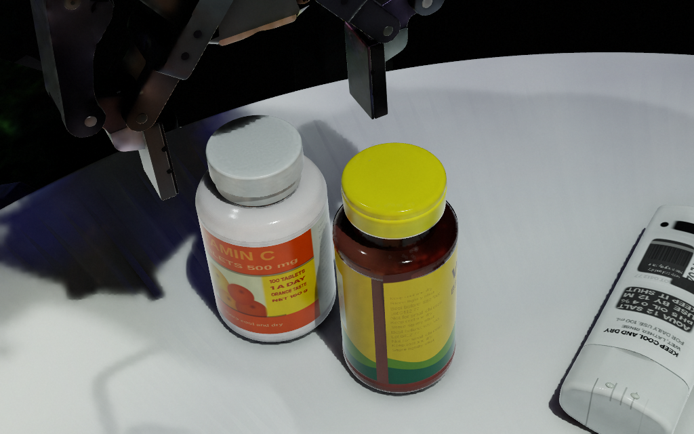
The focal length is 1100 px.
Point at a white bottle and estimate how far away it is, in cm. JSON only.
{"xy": [260, 250], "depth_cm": 45.4}
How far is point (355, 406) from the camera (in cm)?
47.4
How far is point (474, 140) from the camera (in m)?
0.591
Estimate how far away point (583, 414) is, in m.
0.452
